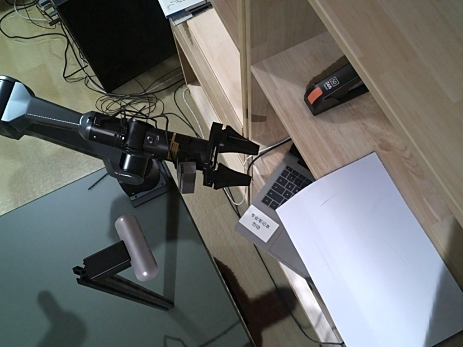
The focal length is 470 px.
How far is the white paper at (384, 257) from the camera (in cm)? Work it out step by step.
Physical span ≈ 19.4 cm
Endpoints: (319, 292), (426, 235)
Span in pixels = √((426 − 319)² + (292 − 235)²) = 121 px
Depth = focal length × physical span / span in pixels = 470 × 19.4 / 121 = 75.4 cm
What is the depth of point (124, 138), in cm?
88.4
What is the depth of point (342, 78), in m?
0.775
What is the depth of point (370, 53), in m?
0.470
